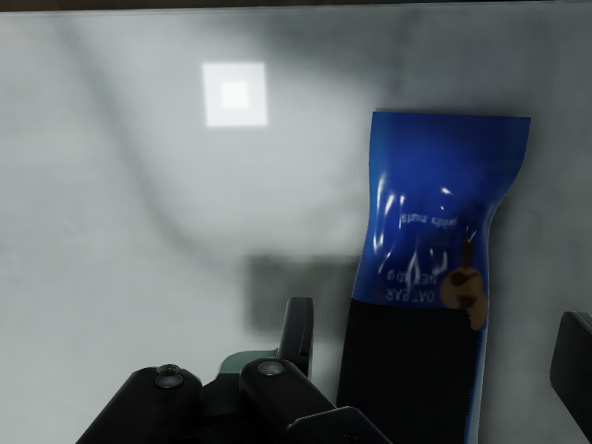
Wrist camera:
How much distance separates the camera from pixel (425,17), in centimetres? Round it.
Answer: It's 17 centimetres away.
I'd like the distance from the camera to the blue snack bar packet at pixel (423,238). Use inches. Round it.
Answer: The blue snack bar packet at pixel (423,238) sits about 7 inches away.
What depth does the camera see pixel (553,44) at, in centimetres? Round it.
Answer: Estimated at 17 centimetres.
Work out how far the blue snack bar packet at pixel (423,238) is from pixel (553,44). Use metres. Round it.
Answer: Looks like 0.06 metres.
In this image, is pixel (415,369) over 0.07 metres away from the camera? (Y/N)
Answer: Y
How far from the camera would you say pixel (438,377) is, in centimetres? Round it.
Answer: I'd say 18 centimetres.
